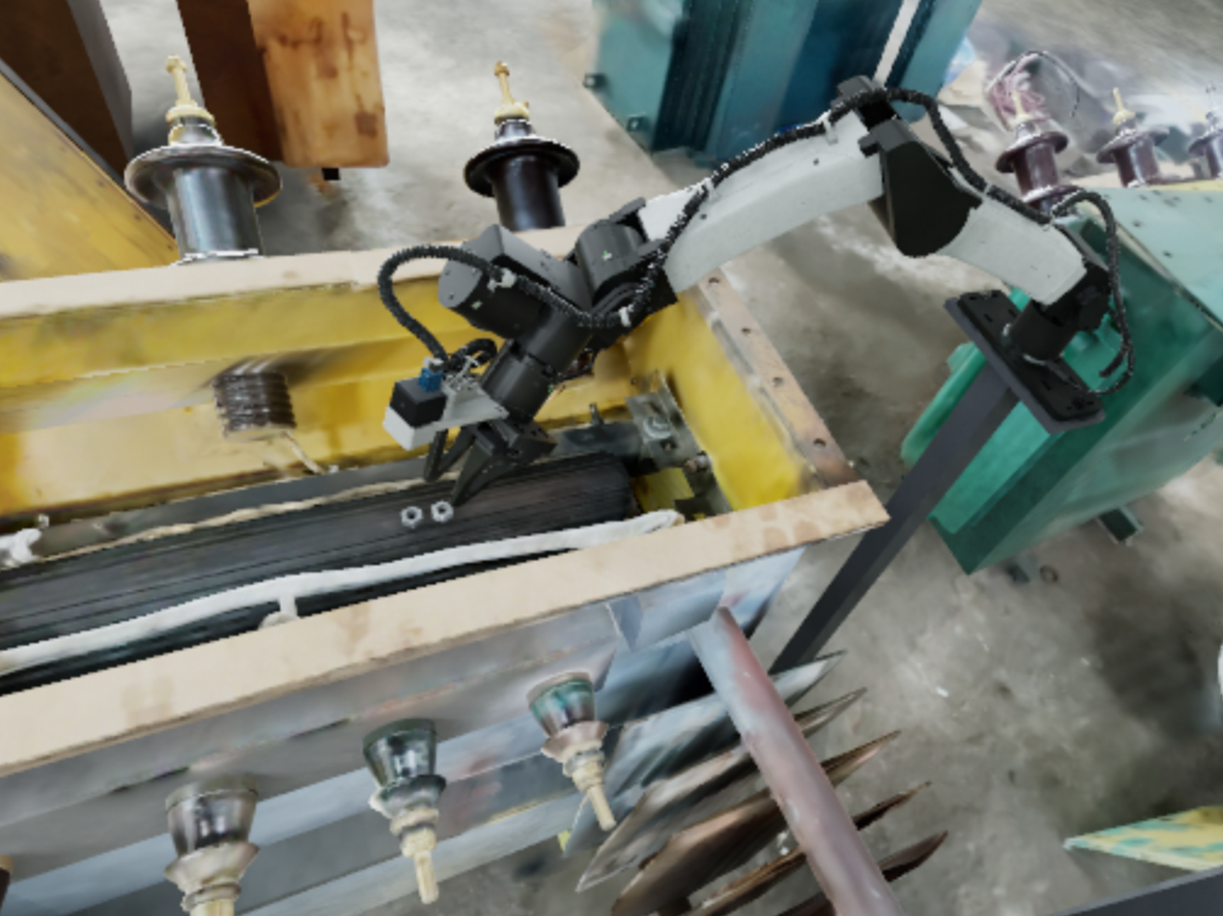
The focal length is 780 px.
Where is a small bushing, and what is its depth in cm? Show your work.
Location: (412, 768)
Opposite edges: (395, 721), (427, 903)
Apparent size = √((427 − 395)² + (903 − 721)²) = 185 px
Actual size ≈ 11.9 cm
Depth = focal length × actual size / apparent size = 780 × 11.9 / 185 = 50.2 cm
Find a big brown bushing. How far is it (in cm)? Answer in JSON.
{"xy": [525, 181], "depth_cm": 87.8}
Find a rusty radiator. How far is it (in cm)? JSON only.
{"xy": [722, 753], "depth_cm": 70.2}
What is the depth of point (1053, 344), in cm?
84.9
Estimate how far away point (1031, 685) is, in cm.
176.8
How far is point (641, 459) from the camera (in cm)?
91.7
